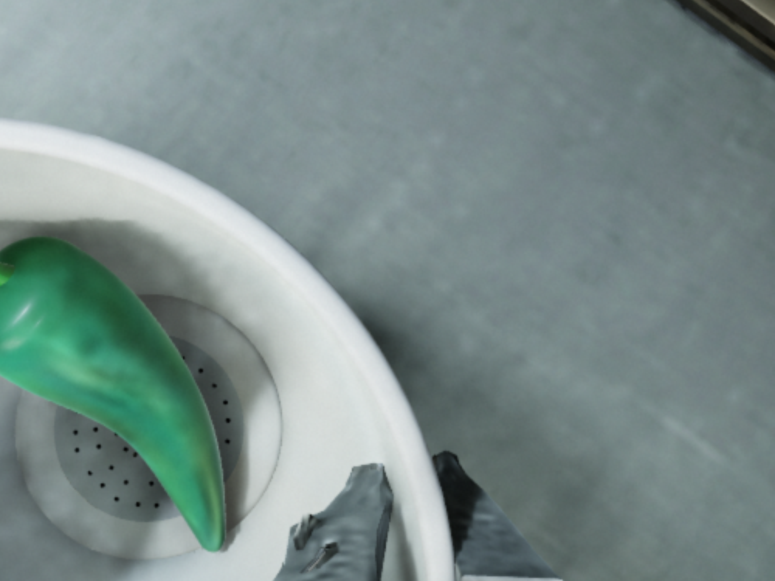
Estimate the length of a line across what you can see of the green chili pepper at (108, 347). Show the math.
Real size ~ 2.6 cm
Endpoints: (61, 405), (144, 305)
Size in the image = sqrt((144 - 61)**2 + (405 - 305)**2) = 130 px
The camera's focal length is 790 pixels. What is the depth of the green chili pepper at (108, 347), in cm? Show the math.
Distance from the camera = focal length * real size / size in the image = 790 * 2.6 / 130 = 15.8 cm
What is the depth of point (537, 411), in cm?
20.9
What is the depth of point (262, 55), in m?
0.210
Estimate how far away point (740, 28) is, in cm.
20.5
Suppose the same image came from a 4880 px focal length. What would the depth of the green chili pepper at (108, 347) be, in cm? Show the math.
Distance from the camera = focal length * real size / size in the image = 4880 * 2.6 / 130 = 97.6 cm
